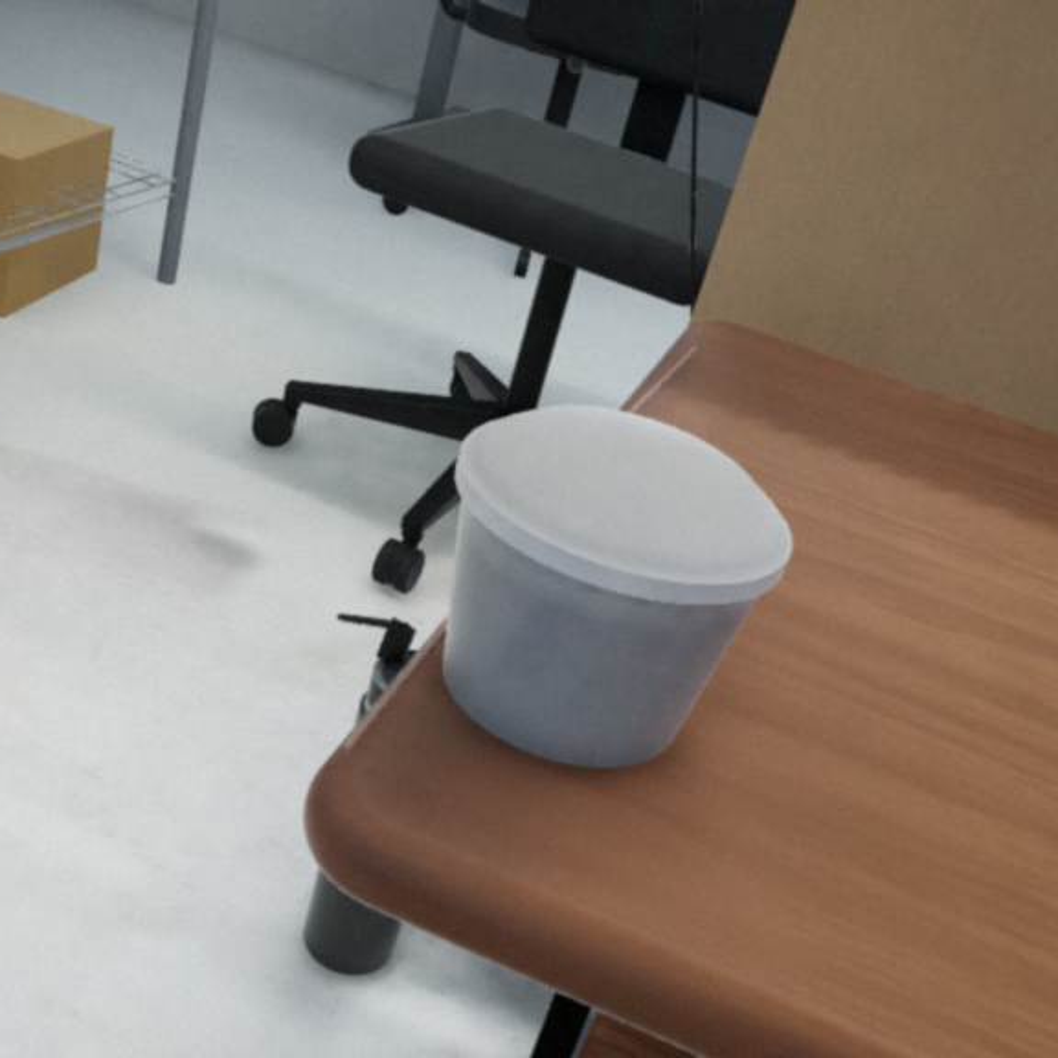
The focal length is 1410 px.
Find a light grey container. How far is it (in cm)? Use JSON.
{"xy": [675, 540], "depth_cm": 26.1}
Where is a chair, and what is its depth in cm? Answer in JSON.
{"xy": [461, 175], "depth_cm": 158.2}
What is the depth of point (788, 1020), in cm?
24.1
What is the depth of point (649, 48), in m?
1.859
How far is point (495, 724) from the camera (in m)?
0.288
